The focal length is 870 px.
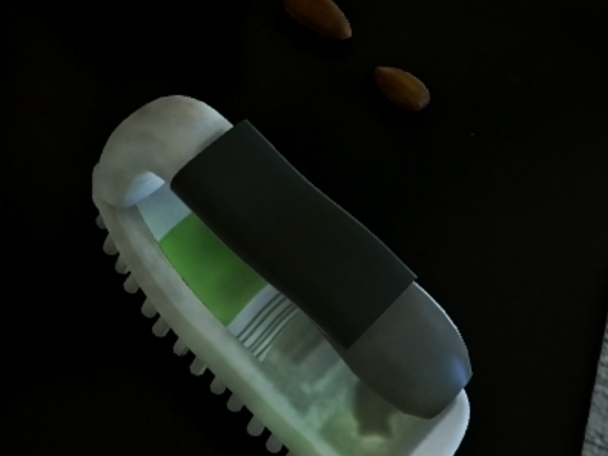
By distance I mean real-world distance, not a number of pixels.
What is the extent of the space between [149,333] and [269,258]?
0.218 feet

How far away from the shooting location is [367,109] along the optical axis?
0.857 feet

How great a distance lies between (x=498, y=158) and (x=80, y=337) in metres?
0.134

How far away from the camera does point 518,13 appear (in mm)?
291

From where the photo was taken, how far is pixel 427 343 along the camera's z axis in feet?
0.533

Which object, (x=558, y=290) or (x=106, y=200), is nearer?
(x=106, y=200)

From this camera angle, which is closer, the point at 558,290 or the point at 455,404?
the point at 455,404

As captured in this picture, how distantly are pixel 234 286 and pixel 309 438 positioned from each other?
38 millimetres

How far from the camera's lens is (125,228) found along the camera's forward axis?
0.199 metres

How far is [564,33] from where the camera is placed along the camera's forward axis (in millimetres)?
292

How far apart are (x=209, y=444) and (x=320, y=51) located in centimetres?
12.4

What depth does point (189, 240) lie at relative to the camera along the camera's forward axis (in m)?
0.200

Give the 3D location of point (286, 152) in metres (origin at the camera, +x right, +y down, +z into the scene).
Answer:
(-0.005, -0.021, 0.248)

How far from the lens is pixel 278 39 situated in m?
0.265

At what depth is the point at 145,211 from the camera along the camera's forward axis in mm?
200

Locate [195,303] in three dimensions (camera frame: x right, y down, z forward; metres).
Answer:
(-0.024, 0.017, 0.194)

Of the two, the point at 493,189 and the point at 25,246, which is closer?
the point at 25,246
